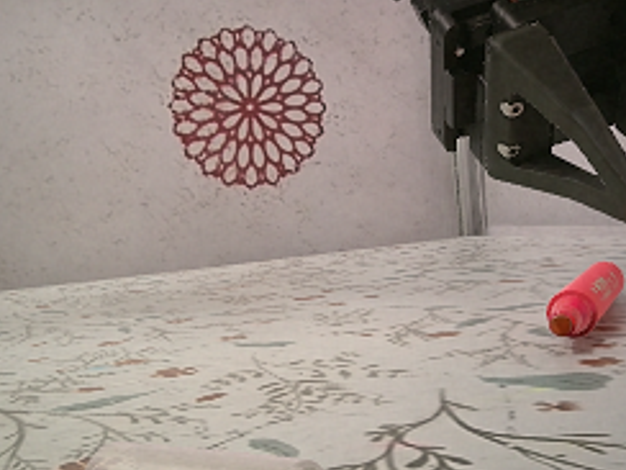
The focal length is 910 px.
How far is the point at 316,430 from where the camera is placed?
0.20 m

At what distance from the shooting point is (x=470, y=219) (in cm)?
101.2

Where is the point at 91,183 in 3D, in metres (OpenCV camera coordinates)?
(-0.226, -0.052, 0.913)

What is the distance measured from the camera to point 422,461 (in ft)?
0.56

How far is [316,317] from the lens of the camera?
40.0 cm

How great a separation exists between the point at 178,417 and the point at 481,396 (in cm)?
7.5

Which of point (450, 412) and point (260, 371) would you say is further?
point (260, 371)

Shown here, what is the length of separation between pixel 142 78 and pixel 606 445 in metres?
0.82

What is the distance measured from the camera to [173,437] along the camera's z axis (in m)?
0.20

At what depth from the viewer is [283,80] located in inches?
38.46

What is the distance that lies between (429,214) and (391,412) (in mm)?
825

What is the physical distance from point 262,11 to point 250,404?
0.79 m

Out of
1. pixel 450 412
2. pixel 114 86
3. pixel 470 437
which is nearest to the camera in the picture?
pixel 470 437

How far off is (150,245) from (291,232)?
0.15 m

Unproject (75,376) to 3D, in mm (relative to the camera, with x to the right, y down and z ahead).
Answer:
(-80, 48, 302)

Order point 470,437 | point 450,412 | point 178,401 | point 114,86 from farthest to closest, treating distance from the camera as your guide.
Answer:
point 114,86 → point 178,401 → point 450,412 → point 470,437

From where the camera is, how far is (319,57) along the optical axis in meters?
0.99

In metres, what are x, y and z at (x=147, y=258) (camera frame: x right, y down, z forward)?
(-0.171, 0.024, 0.929)

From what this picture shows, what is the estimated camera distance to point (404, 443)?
7.21 inches

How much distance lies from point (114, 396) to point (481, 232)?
31.69 inches

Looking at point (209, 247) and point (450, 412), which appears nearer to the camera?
point (450, 412)

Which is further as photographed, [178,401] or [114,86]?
[114,86]

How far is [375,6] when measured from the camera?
100.8cm
